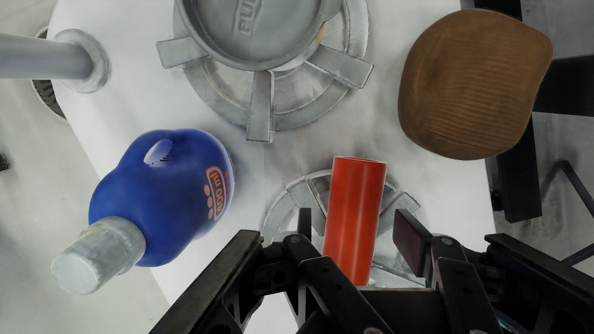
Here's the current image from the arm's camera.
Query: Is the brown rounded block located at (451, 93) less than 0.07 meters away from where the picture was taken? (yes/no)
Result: no
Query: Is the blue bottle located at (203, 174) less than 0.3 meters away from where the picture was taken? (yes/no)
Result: yes
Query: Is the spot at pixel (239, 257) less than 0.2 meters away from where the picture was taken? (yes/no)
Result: yes
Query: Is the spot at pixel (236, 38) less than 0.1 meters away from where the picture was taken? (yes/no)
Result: no
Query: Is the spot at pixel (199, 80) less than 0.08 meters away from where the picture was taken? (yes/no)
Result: no
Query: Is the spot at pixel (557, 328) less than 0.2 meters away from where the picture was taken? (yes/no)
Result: yes
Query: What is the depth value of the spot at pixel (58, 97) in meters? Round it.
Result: approx. 0.21 meters
